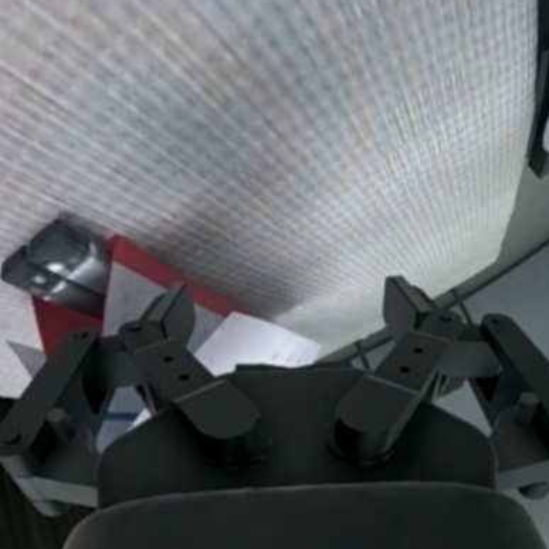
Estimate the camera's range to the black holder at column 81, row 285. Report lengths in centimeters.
18.4
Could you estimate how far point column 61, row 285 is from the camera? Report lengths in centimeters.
17.2
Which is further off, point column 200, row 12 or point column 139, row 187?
point column 139, row 187
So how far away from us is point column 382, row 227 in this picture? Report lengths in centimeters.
27.0
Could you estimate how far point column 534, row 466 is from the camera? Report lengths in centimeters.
5.1
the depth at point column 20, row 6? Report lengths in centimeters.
6.1
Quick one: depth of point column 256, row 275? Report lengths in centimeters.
27.1
